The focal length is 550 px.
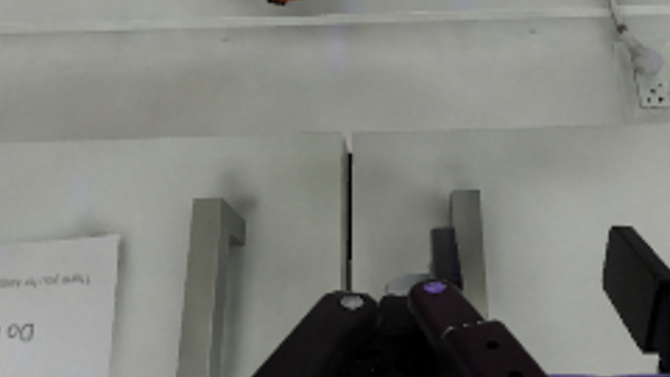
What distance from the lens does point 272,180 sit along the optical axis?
0.891 ft

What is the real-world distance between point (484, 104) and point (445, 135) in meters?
0.390

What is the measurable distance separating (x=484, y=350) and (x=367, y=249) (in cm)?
16.1

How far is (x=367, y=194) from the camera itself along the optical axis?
26.1cm

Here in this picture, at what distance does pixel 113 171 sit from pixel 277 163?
79 mm

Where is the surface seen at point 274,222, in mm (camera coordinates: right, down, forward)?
(-25, 16, 263)

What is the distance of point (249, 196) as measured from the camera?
270 mm

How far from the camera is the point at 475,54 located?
0.656 metres

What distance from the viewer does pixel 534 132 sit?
0.849 feet

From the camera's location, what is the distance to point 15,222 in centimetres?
28.4

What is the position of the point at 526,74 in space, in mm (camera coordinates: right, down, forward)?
(232, -136, 635)

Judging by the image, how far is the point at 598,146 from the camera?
0.823ft

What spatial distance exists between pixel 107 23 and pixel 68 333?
1.850 feet

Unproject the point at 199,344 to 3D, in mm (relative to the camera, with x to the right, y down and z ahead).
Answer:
(-49, 60, 215)

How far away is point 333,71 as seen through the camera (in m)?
0.677

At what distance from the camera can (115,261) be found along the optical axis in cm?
26.2
